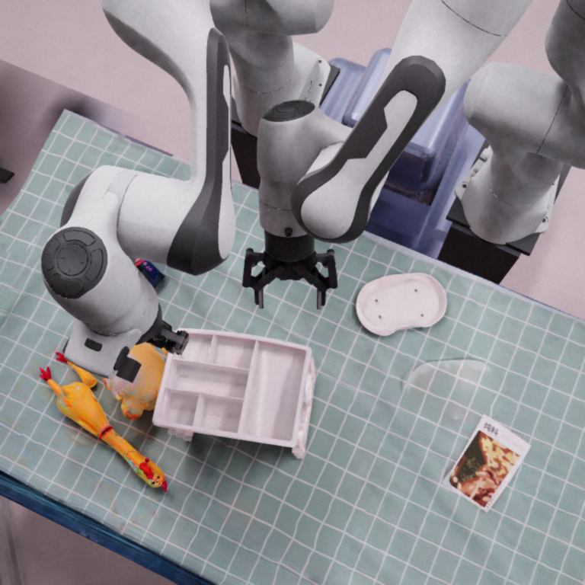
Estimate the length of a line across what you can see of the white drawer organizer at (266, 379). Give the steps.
True size ≈ 24.5 cm
Edges: (162, 378), (312, 402)
Size in the image = √((312 − 162)² + (402 − 378)²) = 152 px
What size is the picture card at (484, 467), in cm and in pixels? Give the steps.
True size ≈ 14.1 cm
Edges: (466, 498), (508, 429)
Size in the image = √((508 − 466)² + (498 − 429)²) = 81 px
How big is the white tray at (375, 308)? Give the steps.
True size ≈ 16.8 cm
Edges: (356, 312), (445, 293)
Size in the image = √((445 − 356)² + (312 − 293)²) = 91 px
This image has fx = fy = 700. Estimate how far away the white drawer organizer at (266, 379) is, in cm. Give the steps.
Depth = focal length × true size ÷ size in the image = 700 × 24.5 ÷ 152 = 112.8 cm
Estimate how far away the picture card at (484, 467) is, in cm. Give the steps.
Depth = focal length × true size ÷ size in the image = 700 × 14.1 ÷ 81 = 121.9 cm
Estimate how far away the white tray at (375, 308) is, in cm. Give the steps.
Depth = focal length × true size ÷ size in the image = 700 × 16.8 ÷ 91 = 129.2 cm
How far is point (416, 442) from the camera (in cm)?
121.4
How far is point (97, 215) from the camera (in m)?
0.717
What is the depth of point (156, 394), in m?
1.193
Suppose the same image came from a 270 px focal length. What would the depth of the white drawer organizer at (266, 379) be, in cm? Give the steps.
Depth = focal length × true size ÷ size in the image = 270 × 24.5 ÷ 152 = 43.5 cm
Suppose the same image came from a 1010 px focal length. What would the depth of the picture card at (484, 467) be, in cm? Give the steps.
Depth = focal length × true size ÷ size in the image = 1010 × 14.1 ÷ 81 = 175.8 cm
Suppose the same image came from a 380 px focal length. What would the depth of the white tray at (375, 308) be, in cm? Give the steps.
Depth = focal length × true size ÷ size in the image = 380 × 16.8 ÷ 91 = 70.2 cm
